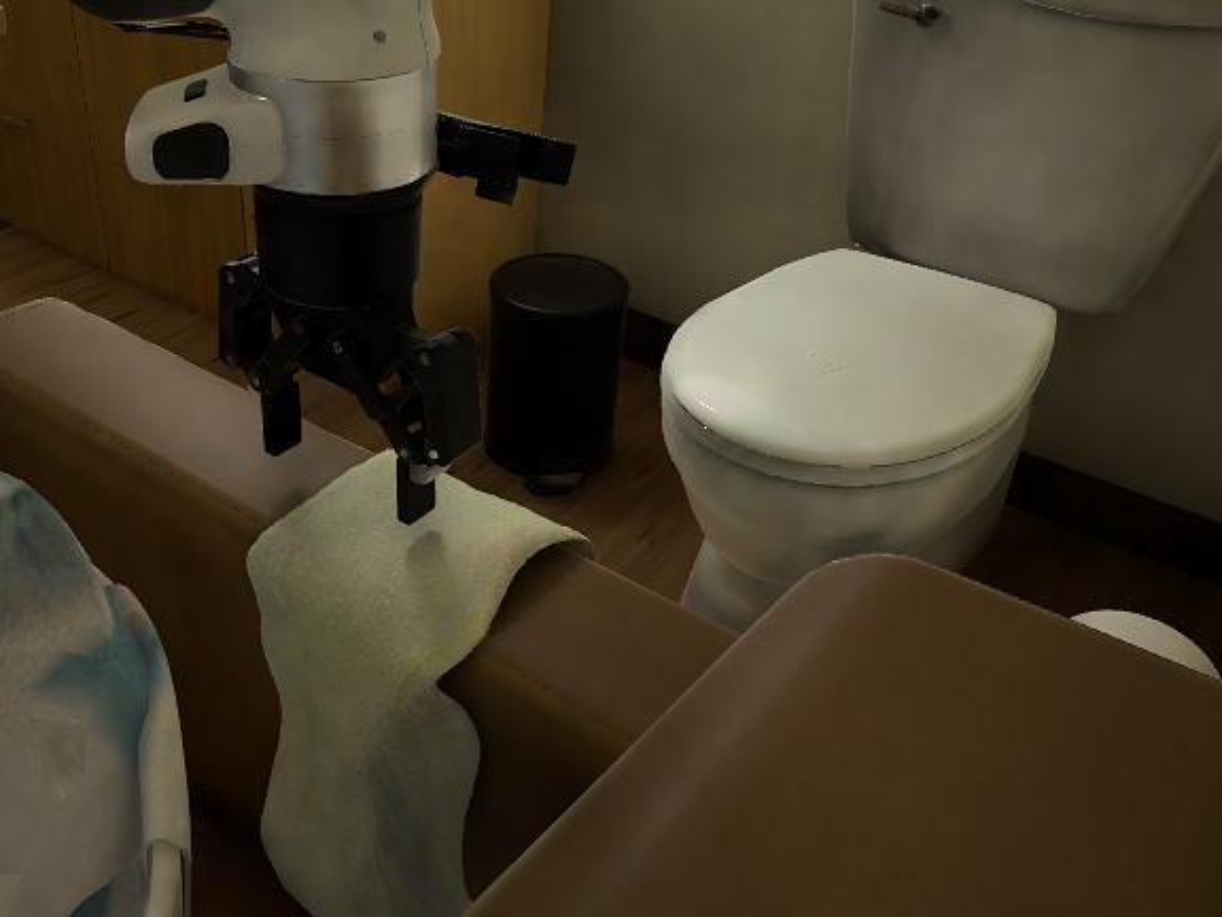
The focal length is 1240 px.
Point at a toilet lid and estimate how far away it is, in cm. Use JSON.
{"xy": [828, 381], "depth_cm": 126.9}
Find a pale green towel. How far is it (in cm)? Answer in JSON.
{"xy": [382, 794], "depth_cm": 58.5}
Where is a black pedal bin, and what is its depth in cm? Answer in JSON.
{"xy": [575, 347], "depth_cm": 174.6}
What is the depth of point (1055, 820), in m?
0.287
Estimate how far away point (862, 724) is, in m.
0.313
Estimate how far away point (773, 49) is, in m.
1.779
